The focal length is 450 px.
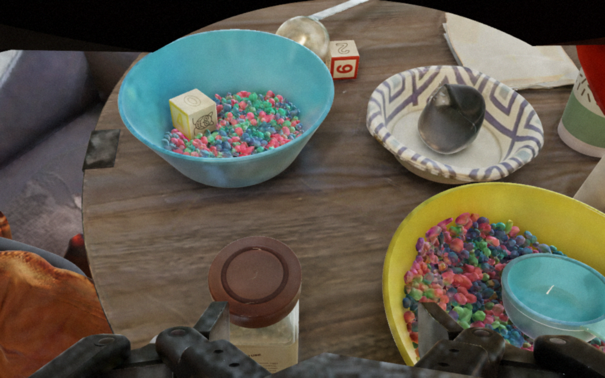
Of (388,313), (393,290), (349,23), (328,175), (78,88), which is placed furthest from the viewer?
(78,88)

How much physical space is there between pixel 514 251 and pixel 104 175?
0.34 meters

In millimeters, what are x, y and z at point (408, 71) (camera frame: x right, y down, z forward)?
(102, -113, 436)

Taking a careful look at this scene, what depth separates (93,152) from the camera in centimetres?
41.4

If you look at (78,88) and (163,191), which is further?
(78,88)

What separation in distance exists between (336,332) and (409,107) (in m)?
0.24

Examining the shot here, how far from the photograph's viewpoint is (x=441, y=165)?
0.35 m

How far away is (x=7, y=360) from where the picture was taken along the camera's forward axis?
2.009ft

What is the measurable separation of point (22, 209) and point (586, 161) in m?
1.25

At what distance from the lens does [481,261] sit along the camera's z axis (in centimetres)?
30.6

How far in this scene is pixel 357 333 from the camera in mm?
308

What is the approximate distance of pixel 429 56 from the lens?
52.7 centimetres

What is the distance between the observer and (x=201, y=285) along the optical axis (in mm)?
329

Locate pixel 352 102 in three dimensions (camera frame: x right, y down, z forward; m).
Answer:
(0.052, -0.090, 0.470)

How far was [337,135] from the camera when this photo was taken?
436mm

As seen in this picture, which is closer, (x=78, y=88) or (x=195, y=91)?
(x=195, y=91)

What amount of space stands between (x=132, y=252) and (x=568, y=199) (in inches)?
12.30
